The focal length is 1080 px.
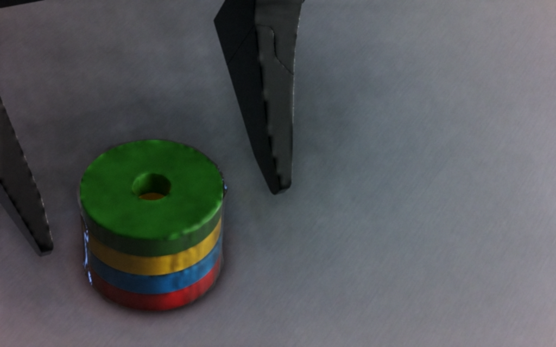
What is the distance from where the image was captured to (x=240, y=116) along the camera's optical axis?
0.396 m

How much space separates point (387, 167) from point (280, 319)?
8.0 centimetres

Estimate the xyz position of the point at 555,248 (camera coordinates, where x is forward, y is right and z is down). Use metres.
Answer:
(0.357, 0.091, 0.025)

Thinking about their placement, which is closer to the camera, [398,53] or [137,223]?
[137,223]

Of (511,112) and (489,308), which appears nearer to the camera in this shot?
(489,308)

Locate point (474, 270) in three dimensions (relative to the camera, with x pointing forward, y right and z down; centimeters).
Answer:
(34.7, 6.3, 3.1)

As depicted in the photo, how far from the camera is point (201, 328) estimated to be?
12.74 inches

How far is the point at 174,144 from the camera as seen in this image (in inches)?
13.14

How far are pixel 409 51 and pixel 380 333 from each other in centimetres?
14.5

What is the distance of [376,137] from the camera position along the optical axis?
39.2 cm

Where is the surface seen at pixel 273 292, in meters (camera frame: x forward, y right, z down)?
(0.335, -0.001, 0.037)

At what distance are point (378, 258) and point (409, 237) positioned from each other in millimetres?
15

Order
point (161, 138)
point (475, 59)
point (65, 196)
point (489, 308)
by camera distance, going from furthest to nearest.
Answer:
point (475, 59) > point (161, 138) > point (65, 196) > point (489, 308)

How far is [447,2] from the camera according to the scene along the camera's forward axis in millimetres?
458

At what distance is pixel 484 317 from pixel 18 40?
21.0 centimetres

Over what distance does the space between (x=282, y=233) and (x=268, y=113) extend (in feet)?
0.146

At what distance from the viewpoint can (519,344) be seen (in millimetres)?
326

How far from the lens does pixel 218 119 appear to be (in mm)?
394

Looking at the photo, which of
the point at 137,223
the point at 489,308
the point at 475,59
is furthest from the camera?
the point at 475,59

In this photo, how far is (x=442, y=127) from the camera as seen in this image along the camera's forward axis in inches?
15.68

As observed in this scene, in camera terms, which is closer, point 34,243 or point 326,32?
point 34,243

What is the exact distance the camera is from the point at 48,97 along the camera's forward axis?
39.7 cm

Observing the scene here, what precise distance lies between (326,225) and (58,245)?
8.7 centimetres
